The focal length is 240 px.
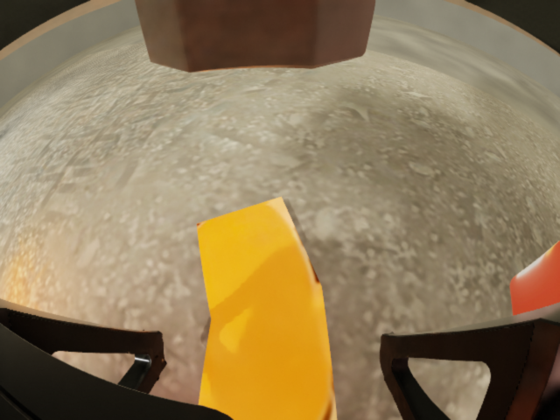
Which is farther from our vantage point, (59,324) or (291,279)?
(291,279)

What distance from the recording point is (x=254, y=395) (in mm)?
84

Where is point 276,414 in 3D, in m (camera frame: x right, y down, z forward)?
(-0.002, 0.088, 0.079)

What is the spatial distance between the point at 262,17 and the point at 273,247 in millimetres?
117

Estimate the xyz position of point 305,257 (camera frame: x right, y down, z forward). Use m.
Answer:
(0.014, 0.025, 0.127)

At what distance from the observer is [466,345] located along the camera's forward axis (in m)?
0.038

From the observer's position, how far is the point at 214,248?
0.430ft

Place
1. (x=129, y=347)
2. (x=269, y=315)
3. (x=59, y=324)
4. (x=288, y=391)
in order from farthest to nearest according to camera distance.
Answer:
(x=269, y=315) → (x=288, y=391) → (x=129, y=347) → (x=59, y=324)

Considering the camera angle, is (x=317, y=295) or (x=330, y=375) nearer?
(x=330, y=375)

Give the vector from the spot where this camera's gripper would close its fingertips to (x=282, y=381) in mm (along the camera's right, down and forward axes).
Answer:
(5, 18, 5)

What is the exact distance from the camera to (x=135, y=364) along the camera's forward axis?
6.8 cm

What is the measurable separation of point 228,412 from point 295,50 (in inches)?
4.84

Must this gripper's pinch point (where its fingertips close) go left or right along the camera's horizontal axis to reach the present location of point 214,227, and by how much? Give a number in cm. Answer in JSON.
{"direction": "left", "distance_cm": 3.4}

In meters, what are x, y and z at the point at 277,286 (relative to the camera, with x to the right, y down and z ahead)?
(-0.001, 0.038, 0.117)

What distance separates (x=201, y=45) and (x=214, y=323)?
11.2 centimetres

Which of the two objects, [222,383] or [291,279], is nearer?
[222,383]

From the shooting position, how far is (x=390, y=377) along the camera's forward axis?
6.8 cm

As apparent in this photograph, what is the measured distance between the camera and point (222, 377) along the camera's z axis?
89 millimetres

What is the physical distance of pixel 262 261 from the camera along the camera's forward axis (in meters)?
0.126

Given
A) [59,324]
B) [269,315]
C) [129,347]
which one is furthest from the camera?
[269,315]

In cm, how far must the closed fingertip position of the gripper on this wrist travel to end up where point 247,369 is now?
2.0

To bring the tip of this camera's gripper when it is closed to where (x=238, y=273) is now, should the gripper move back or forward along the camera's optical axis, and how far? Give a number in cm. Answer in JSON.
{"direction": "forward", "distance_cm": 3.9}

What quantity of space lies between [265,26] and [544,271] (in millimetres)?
170

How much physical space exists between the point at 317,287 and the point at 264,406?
0.063 meters

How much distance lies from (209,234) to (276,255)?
0.136ft

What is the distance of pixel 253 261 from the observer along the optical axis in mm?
126

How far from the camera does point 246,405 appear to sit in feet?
0.267
